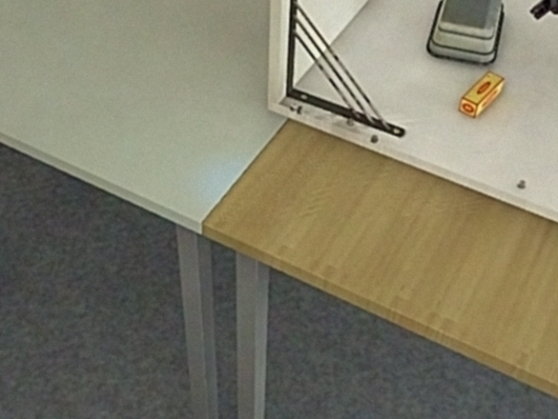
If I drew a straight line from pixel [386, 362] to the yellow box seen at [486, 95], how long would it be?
~0.79 metres
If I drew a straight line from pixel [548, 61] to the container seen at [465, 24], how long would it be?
~0.16 metres
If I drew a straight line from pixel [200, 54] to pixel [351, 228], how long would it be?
~0.43 metres
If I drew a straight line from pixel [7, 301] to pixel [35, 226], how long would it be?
~0.23 metres
